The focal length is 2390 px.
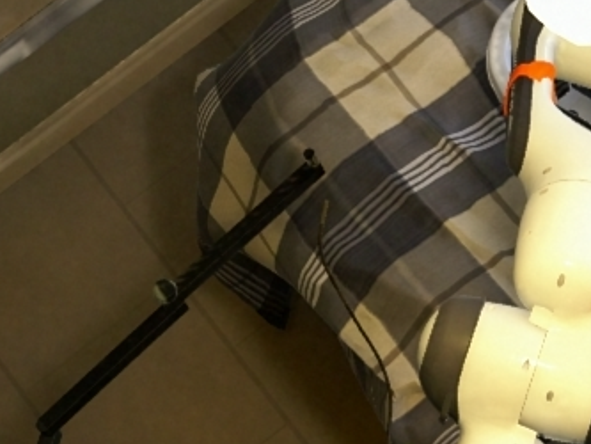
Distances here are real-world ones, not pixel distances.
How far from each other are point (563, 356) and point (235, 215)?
1099mm

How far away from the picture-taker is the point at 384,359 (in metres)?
2.995

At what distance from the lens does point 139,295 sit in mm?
3810

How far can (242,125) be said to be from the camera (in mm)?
3160

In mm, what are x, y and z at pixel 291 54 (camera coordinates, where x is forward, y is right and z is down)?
(3139, -5, -220)

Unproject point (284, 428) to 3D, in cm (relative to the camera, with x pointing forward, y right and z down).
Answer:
(369.1, -1.6, 31.9)

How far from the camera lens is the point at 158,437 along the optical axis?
3.723m

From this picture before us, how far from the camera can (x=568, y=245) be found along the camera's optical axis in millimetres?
2163

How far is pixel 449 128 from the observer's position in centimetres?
304.8

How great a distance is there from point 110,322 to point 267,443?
0.330m

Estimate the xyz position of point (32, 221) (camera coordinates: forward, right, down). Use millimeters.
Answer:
(3889, -427, -1)

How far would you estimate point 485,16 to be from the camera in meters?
3.080

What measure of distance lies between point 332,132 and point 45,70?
0.801 m

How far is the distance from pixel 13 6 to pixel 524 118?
147.5 centimetres

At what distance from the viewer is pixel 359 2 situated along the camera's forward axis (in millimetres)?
3121

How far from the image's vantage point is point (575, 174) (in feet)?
7.284
